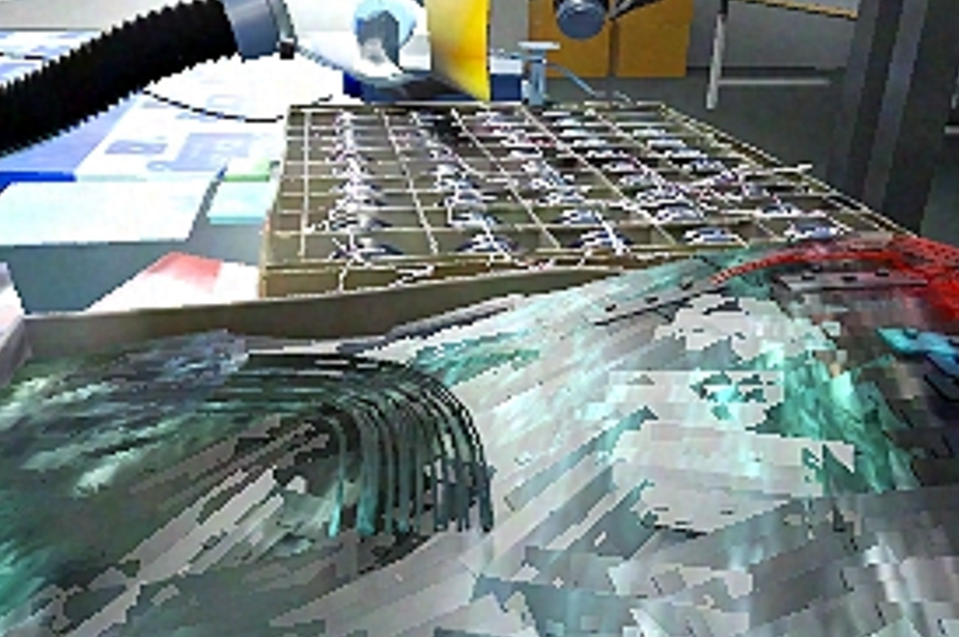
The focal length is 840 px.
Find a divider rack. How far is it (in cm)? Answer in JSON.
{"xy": [614, 120], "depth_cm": 84.6}
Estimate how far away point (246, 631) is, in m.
0.200
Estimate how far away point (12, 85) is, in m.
0.647
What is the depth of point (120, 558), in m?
0.233
